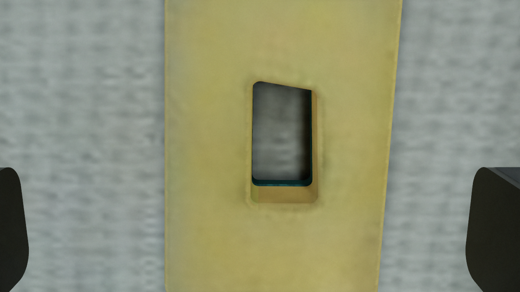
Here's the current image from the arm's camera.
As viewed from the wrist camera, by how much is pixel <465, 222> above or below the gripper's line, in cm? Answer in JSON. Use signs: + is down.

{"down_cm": 4.0}

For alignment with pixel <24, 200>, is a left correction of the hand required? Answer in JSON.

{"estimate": true}

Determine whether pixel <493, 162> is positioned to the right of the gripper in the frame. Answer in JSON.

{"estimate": true}

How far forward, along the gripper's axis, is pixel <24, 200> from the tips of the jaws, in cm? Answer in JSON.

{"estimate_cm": 8.4}

